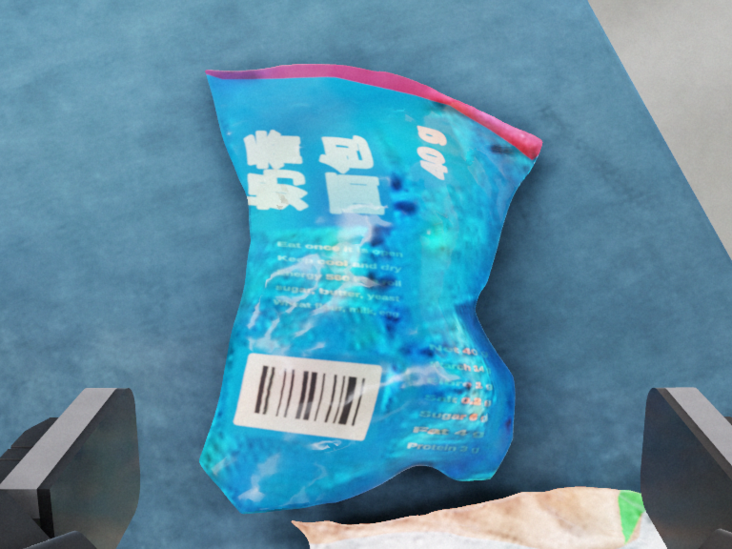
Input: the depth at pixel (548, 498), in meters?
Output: 0.269
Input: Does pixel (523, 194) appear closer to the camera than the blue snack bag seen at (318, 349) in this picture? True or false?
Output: false
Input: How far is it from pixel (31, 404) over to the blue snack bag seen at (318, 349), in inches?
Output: 4.4
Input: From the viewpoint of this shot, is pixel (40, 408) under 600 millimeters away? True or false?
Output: true
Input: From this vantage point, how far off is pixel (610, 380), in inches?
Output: 12.3
